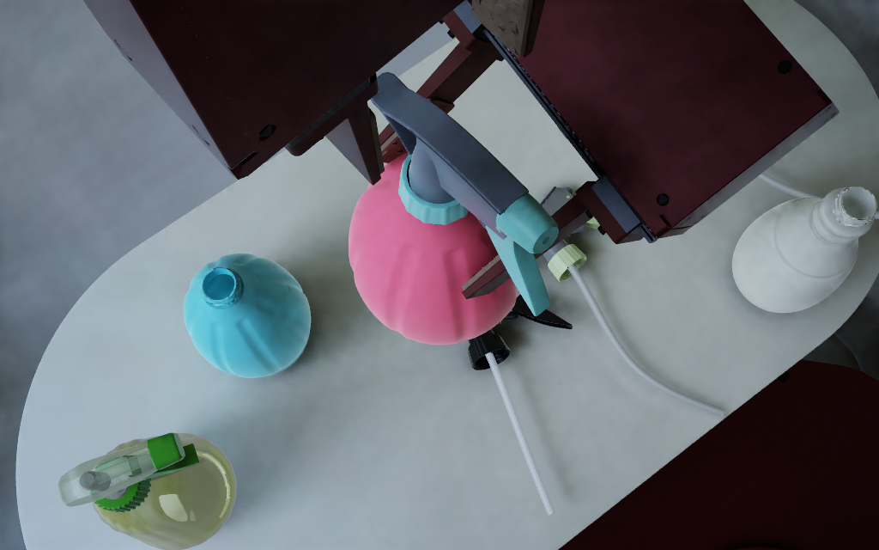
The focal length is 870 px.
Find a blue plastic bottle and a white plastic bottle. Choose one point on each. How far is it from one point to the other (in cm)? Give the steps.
Blue plastic bottle: at (270, 326), depth ≈ 61.4 cm
White plastic bottle: at (812, 257), depth ≈ 61.3 cm
Gap in the image plane ≈ 38.3 cm
Depth gap = 61.4 - 61.3 = 0.1 cm
Distance = √(gap in the image plane² + depth gap²) = √(38.3² + 0.1²) = 38.3 cm
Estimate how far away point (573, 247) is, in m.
0.702
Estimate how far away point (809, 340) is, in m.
0.707
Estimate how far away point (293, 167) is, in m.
0.750
